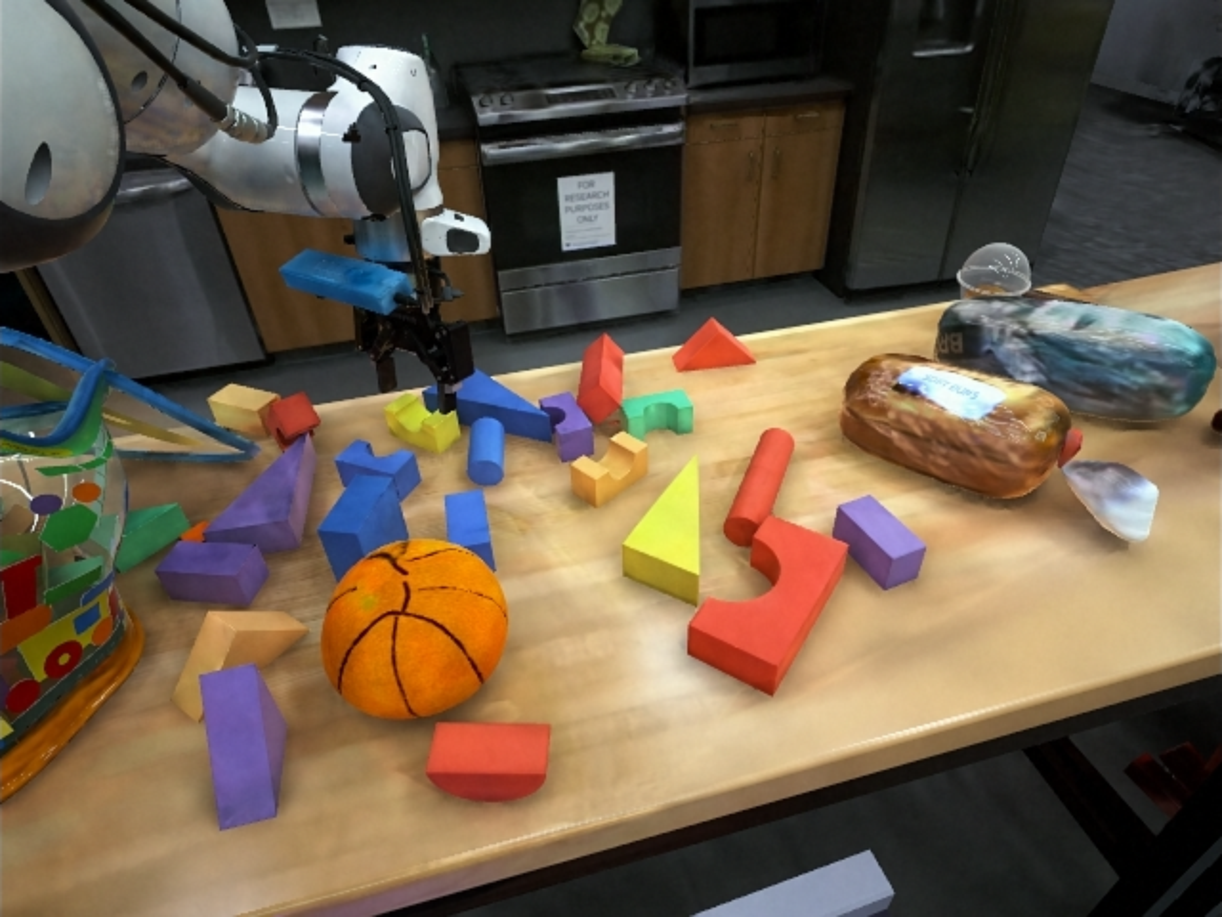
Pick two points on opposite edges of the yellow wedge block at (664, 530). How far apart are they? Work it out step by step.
Actual size ≈ 5.7 cm
Edges: (633, 530), (698, 530)
Apparent size = 698 − 633 = 65 px
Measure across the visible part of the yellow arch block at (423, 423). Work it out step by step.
Actual size ≈ 9.0 cm
Edges: (383, 407), (460, 438)
Apparent size = √((460 − 383)² + (438 − 407)²) = 83 px
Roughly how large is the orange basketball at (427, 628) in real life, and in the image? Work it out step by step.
Actual size ≈ 12.9 cm
Edges: (323, 628), (507, 628)
Apparent size = 507 − 323 = 184 px
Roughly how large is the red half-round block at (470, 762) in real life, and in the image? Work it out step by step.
Actual size ≈ 7.9 cm
Edges: (427, 762), (547, 762)
Apparent size = 547 − 427 = 120 px
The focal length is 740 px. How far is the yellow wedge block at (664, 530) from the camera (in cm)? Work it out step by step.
Depth = focal length × actual size ÷ apparent size = 740 × 5.7 ÷ 65 = 64.9 cm
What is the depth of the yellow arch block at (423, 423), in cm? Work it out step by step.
Depth = focal length × actual size ÷ apparent size = 740 × 9.0 ÷ 83 = 80.2 cm
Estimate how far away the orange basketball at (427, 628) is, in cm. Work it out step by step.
Depth = focal length × actual size ÷ apparent size = 740 × 12.9 ÷ 184 = 51.9 cm
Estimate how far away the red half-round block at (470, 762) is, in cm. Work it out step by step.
Depth = focal length × actual size ÷ apparent size = 740 × 7.9 ÷ 120 = 48.7 cm
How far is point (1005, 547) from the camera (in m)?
0.672
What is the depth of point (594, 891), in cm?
139.4
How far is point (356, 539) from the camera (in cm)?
61.4
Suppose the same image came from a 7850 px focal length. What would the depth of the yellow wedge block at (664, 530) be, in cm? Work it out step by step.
Depth = focal length × actual size ÷ apparent size = 7850 × 5.7 ÷ 65 = 688.4 cm
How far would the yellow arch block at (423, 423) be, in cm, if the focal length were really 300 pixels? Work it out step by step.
Depth = focal length × actual size ÷ apparent size = 300 × 9.0 ÷ 83 = 32.5 cm
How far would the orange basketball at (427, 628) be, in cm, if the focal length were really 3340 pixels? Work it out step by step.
Depth = focal length × actual size ÷ apparent size = 3340 × 12.9 ÷ 184 = 234.2 cm
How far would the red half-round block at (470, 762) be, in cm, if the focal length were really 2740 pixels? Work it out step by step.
Depth = focal length × actual size ÷ apparent size = 2740 × 7.9 ÷ 120 = 180.4 cm
